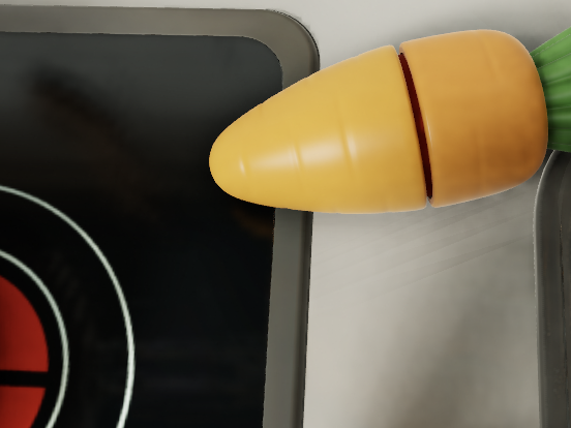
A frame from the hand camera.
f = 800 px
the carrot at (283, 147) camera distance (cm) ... 16.5
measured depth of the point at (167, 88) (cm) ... 20.1
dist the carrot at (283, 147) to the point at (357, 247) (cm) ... 3.7
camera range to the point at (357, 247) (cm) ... 18.9
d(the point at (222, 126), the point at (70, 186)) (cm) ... 3.9
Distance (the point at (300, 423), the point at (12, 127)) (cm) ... 10.0
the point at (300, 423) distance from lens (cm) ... 18.0
